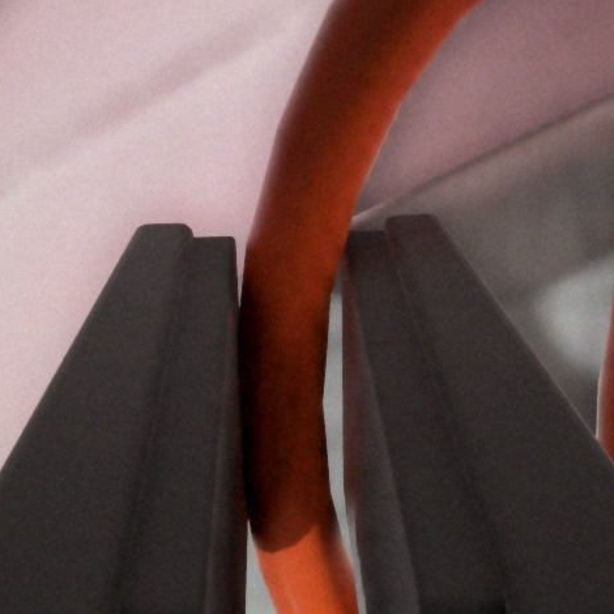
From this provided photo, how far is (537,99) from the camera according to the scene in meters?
0.091

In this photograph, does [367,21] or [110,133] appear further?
[110,133]

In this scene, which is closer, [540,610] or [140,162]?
[540,610]

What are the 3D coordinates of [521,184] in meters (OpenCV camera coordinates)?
(0.020, -0.011, 0.093)

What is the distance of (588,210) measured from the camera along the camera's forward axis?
0.308 feet

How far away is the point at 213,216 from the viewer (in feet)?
0.310

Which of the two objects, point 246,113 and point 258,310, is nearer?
point 258,310

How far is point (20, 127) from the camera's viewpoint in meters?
0.090

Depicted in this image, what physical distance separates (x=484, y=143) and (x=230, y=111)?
0.077 ft

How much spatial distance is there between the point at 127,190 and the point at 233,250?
2.8 cm

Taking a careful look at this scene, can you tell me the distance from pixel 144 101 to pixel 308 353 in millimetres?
35

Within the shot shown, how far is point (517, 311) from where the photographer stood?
0.098 meters

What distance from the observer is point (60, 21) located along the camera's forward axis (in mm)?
87

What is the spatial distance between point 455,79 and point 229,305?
4.0cm

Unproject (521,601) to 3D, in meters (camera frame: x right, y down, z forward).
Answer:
(0.007, 0.010, 0.034)

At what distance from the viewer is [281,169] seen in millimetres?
62

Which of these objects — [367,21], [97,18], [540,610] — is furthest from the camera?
[97,18]

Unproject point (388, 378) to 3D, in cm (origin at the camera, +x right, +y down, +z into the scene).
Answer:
(0.4, 0.4, 5.1)

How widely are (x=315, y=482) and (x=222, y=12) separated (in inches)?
1.66

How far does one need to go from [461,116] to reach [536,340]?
0.024 metres

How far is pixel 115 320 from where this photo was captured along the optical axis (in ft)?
0.184

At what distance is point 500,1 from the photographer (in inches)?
3.43

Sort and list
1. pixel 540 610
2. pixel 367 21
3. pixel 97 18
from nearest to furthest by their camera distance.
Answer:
1. pixel 540 610
2. pixel 367 21
3. pixel 97 18
